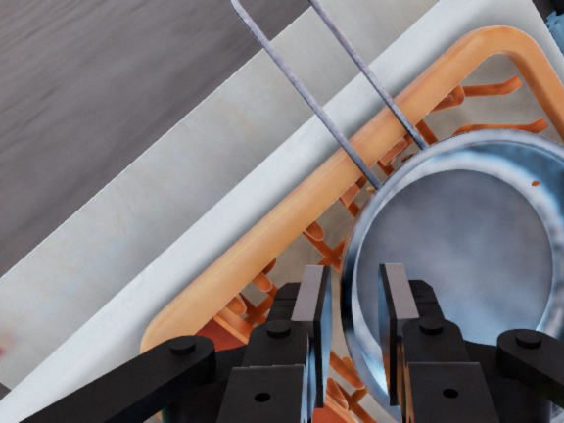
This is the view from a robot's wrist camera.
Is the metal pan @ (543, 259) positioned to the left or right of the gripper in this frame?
Aligning the TCP with the metal pan @ (543, 259) requires a shift to the right.
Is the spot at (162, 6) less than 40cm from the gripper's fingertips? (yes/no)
Yes.
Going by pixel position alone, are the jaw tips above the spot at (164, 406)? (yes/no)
Yes.
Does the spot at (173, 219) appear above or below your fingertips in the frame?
The spot at (173, 219) appears above the fingertips in the frame.
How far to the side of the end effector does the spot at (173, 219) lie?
In the left-right direction, the spot at (173, 219) is displaced from the claw by 8.2cm left.
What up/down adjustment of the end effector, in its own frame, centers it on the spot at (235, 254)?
The TCP, moving up or down in gripper coordinates to center on the spot at (235, 254), needs to go 1.3cm up.
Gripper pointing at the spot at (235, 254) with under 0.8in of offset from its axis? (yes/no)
No.
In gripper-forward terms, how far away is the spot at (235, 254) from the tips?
To be level with the spot at (235, 254), the gripper must still advance 0.6cm.
